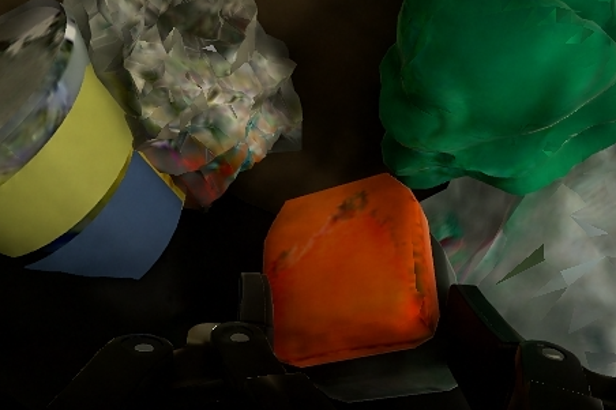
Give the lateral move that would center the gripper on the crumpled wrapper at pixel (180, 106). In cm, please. 5 cm left
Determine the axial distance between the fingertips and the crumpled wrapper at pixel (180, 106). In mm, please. 17 mm
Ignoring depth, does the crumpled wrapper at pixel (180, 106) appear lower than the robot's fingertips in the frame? no
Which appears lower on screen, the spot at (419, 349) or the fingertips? the spot at (419, 349)
